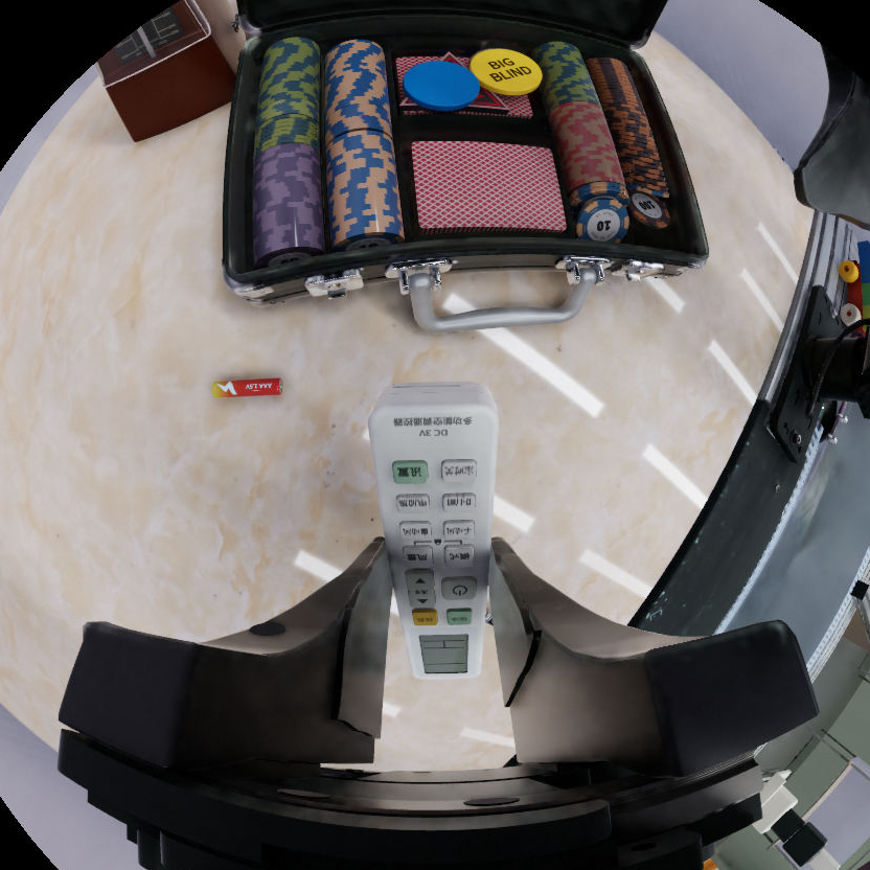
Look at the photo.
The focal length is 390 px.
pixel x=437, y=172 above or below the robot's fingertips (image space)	above
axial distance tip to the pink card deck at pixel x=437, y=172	0.170 m
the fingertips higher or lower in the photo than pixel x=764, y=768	higher
